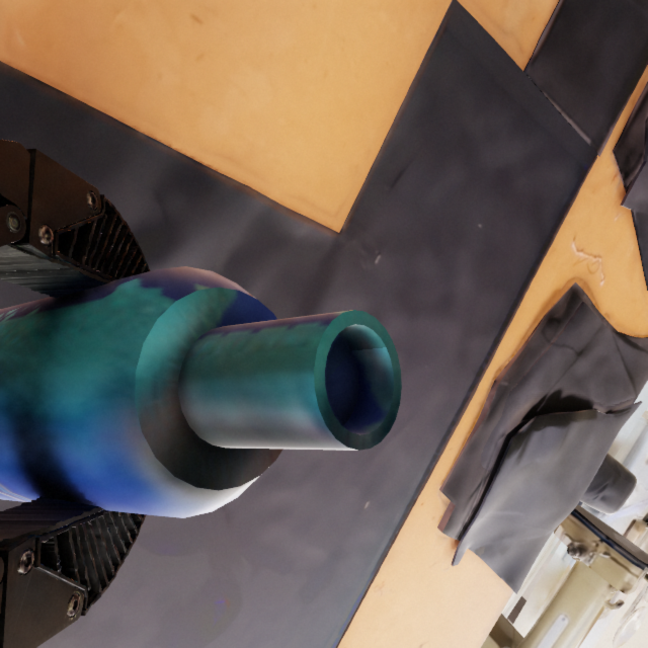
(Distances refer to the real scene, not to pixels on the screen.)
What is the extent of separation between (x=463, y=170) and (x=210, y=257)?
0.227 meters

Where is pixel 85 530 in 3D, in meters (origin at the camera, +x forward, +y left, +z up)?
(0.136, 0.063, -0.055)

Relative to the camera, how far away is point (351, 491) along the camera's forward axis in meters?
0.514

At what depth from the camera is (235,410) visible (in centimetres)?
11.1

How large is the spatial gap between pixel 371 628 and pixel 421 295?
1.426ft

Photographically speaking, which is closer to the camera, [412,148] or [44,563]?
[44,563]

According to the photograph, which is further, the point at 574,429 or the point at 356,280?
the point at 574,429

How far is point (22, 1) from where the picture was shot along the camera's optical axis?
25.3cm

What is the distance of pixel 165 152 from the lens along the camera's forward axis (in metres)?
0.310

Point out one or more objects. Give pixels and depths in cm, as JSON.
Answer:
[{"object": "large blue-teal cylinder", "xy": [120, 384], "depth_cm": 11.8}]

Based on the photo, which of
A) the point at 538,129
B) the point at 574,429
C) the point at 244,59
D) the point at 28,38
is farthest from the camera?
the point at 574,429

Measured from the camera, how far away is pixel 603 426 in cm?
70.1

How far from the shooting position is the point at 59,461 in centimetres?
13.0

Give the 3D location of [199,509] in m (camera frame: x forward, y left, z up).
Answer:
(0.138, 0.033, -0.050)

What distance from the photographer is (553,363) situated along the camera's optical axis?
1.947ft

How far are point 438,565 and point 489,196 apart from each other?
0.465 metres

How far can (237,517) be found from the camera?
45.0 cm

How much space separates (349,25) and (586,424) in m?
0.561
